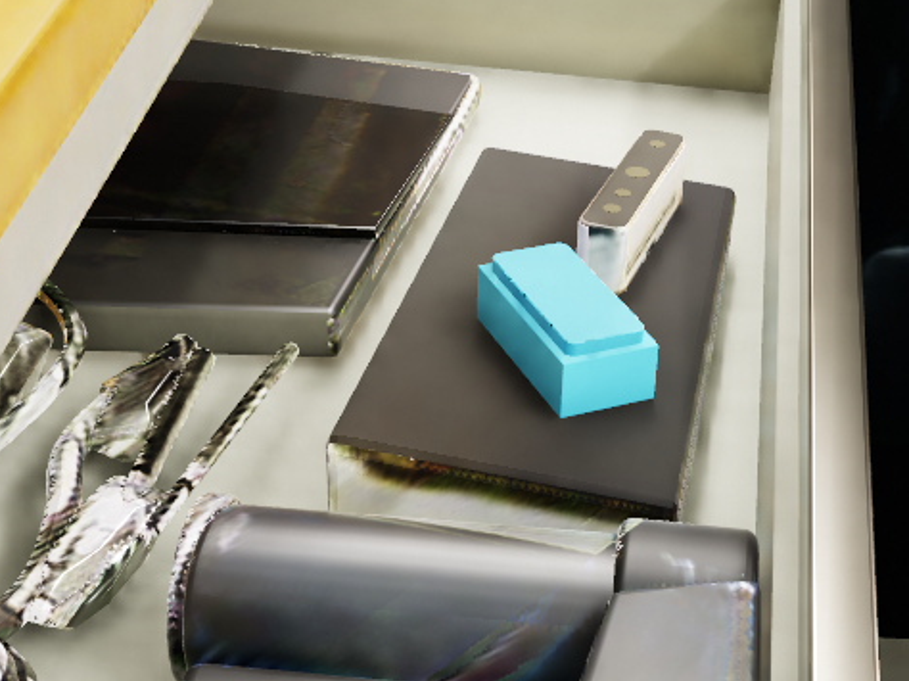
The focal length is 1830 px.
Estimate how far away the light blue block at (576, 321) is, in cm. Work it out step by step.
Physical size ≈ 3.8 cm
Endpoints: (519, 369), (613, 292)
Size in pixels = √((613 - 519)² + (369 - 292)²) = 122 px
Depth = focal length · physical size / size in pixels = 1830 · 3.8 / 122 = 57.0 cm
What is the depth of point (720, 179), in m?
0.746
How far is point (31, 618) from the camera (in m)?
0.498
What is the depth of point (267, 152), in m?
0.686
